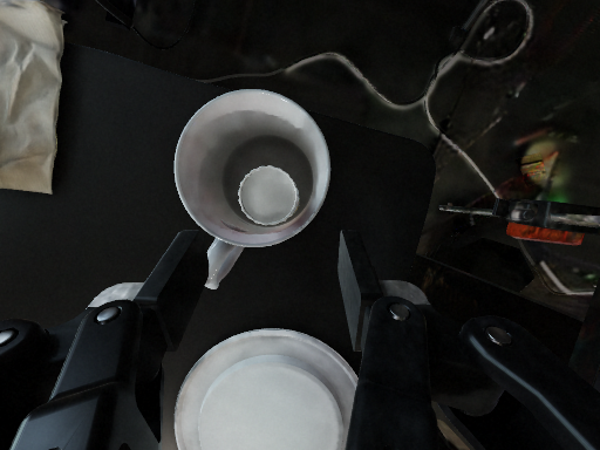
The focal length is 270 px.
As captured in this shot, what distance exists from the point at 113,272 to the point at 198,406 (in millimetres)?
157

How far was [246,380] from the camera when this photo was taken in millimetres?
256

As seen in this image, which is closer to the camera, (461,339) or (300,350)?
(461,339)

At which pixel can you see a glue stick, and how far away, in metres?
(258, 199), 0.136 metres

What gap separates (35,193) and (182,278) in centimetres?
28.3

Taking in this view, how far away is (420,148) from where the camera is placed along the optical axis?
10.03 inches

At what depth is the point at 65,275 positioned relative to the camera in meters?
0.27

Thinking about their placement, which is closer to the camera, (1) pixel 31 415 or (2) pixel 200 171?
(1) pixel 31 415

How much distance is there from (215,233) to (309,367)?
175 mm

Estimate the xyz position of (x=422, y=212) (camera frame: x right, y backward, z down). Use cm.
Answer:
(11.7, -25.9, -1.2)

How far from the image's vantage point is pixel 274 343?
10.37 inches

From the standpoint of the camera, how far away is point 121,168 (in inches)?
10.14

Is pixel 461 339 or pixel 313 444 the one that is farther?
pixel 313 444

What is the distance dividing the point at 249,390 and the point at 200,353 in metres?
0.06

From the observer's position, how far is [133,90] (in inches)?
9.95

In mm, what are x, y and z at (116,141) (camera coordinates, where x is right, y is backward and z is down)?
(-174, -256, -79)

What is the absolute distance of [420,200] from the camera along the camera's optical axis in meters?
0.26

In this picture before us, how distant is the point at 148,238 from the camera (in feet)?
0.86
